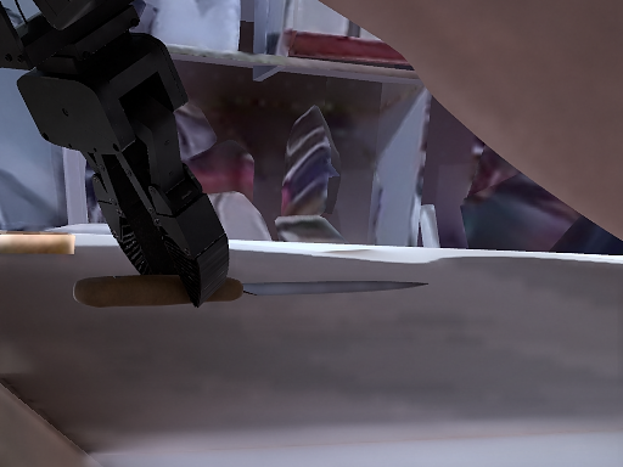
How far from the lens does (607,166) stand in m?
1.404

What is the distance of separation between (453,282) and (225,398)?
611mm

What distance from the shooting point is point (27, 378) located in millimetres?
721

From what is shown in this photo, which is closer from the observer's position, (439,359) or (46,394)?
(46,394)

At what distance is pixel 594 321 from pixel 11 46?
2.062 feet

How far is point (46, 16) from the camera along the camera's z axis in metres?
0.663

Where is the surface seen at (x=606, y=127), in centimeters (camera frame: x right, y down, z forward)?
(28.8, -10.4, 129.2)

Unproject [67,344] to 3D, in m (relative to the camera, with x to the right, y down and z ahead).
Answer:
(-0.151, 0.069, 0.821)

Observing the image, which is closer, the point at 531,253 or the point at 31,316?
the point at 31,316

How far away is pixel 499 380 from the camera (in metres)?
0.851

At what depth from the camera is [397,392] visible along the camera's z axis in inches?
30.85

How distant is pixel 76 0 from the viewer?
0.636 meters

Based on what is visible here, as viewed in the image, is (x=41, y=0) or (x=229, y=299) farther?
(x=229, y=299)

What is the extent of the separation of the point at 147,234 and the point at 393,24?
2.013ft

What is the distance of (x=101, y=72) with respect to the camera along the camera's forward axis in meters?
0.714

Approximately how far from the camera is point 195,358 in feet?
2.693

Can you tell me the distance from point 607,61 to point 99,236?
556 millimetres

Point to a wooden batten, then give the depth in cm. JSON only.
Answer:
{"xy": [55, 245], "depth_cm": 121.7}

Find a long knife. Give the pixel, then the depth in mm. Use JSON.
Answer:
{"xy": [106, 298], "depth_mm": 759}
